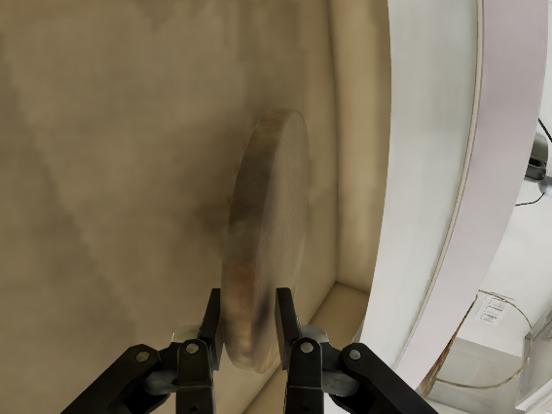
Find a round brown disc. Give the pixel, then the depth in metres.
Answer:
(260,223), 0.120 metres

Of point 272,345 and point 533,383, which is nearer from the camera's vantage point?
point 272,345

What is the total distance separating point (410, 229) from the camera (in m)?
0.24

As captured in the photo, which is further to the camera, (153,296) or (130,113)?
(153,296)

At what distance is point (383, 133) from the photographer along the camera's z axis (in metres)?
0.32

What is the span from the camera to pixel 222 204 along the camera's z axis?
7.85 inches

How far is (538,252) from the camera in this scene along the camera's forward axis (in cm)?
68.8

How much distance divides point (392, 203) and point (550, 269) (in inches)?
36.52

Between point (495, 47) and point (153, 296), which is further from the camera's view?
point (153, 296)

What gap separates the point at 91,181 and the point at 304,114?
200 millimetres

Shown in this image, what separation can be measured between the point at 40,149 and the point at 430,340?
32.7cm

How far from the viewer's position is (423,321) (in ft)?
0.79

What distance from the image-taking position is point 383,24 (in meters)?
0.25

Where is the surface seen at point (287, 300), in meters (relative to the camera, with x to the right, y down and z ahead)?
(0.006, 0.044, 0.136)

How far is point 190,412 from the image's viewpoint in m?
0.07

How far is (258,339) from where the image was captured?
140 millimetres

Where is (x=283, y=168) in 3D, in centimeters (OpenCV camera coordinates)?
(0.4, -2.0, 15.2)

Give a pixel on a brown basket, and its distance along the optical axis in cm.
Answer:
(424, 384), 53.0 cm

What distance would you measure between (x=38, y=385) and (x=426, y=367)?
0.34 metres
